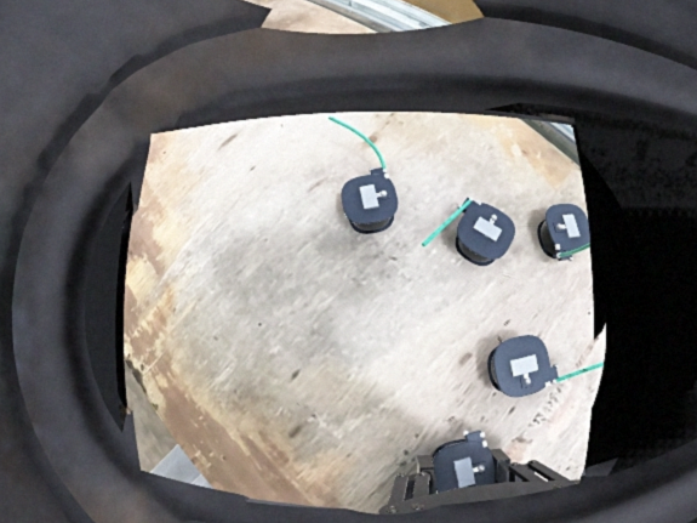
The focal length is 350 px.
**Question:** Relative to my gripper, is the black component located at (378,208) on the left or the right?
**Answer:** Left, as far as I can tell.

**Question:** What distance along the pointing axis separates the jaws from the black component located at (378,208)?
**Answer:** Approx. 0.4 inches.

